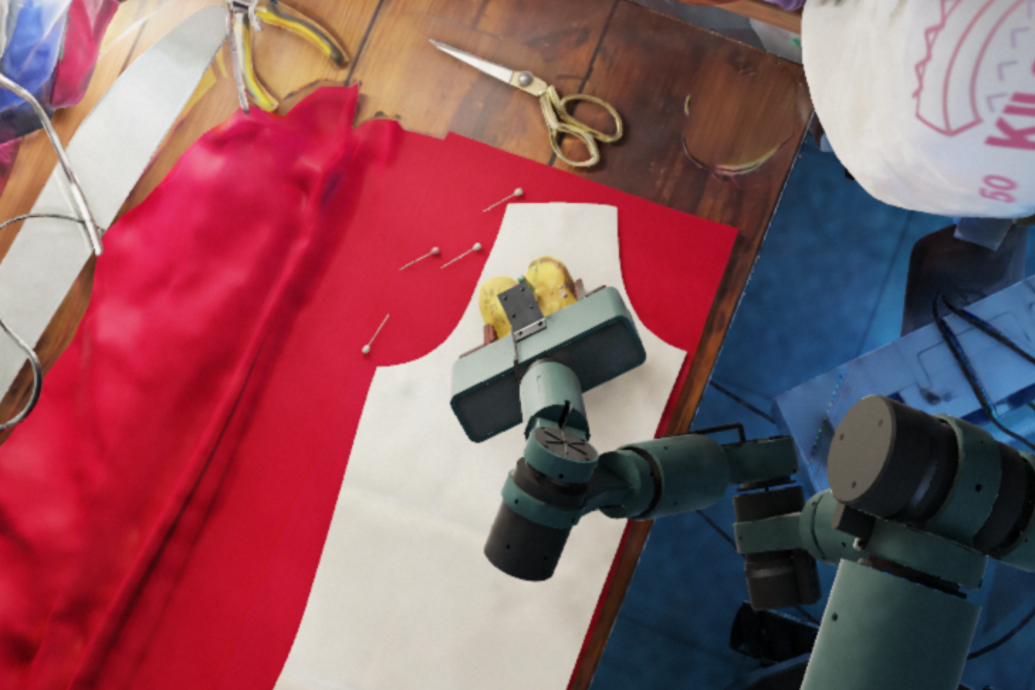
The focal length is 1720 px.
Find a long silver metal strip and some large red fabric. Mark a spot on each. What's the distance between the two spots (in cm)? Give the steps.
Long silver metal strip: at (128, 141), depth ≈ 156.1 cm
Large red fabric: at (148, 612), depth ≈ 150.9 cm
Difference in the image plane ≈ 41.7 cm
Depth difference = 156.1 - 150.9 = 5.2 cm
Total distance = √(difference in the image plane² + depth difference²) = √(41.7² + 5.2²) = 42.0 cm
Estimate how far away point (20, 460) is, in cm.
152.4
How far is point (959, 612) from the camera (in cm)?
107.4
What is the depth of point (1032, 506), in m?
1.169
